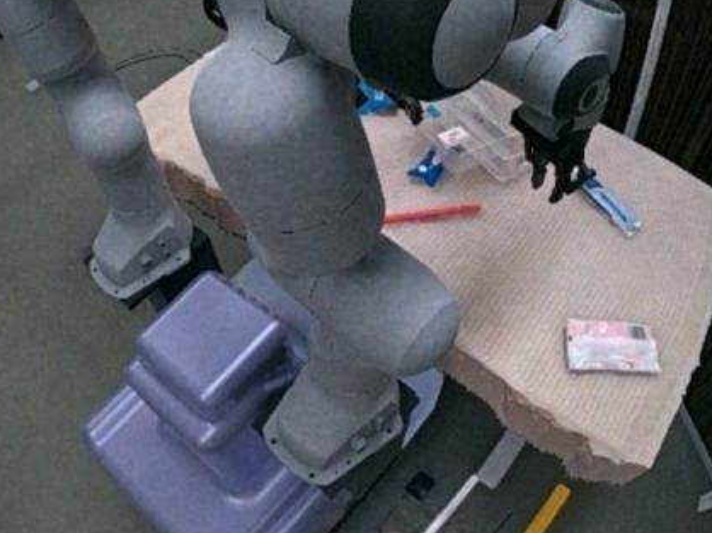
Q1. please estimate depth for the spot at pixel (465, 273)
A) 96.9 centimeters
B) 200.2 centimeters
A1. A)

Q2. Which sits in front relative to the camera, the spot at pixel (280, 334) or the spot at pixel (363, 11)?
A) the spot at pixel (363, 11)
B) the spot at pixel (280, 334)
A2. A)

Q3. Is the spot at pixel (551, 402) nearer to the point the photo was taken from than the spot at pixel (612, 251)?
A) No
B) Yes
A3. B)

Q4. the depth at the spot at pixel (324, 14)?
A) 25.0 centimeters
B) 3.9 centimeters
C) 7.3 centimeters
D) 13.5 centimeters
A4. A)

